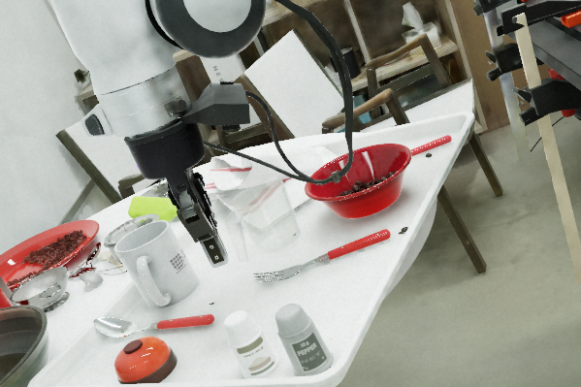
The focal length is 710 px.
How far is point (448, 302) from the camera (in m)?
2.102
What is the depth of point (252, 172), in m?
1.125
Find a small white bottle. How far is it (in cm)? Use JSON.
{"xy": [256, 359], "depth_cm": 74.4}
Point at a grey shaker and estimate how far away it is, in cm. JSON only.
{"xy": [300, 338], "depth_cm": 70.1}
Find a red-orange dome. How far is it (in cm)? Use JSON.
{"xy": [129, 370], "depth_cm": 80.6}
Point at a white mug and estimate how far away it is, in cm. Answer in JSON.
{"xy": [155, 264], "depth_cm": 95.3}
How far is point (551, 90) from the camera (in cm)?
83.2
